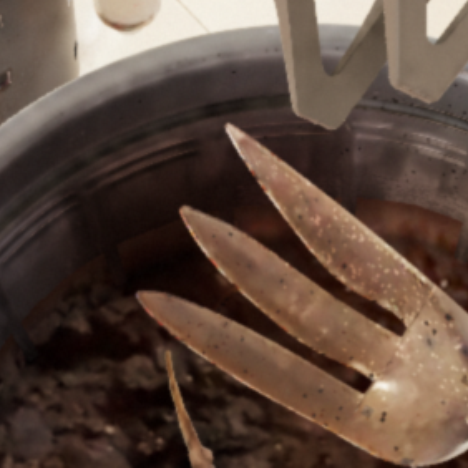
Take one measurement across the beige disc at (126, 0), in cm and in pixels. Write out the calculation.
Physical size ≈ 2.8 cm
Opposite edges: (92, 0), (160, 0)
Size in the image = 160 - 92 = 68 px
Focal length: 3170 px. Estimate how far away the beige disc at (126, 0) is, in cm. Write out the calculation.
Distance from the camera = focal length * physical size / size in the image = 3170 * 2.8 / 68 = 130.5 cm
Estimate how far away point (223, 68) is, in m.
1.111
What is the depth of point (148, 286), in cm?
116.3
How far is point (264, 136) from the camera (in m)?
1.142
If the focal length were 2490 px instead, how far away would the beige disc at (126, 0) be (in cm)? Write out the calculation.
Distance from the camera = focal length * physical size / size in the image = 2490 * 2.8 / 68 = 102.5 cm
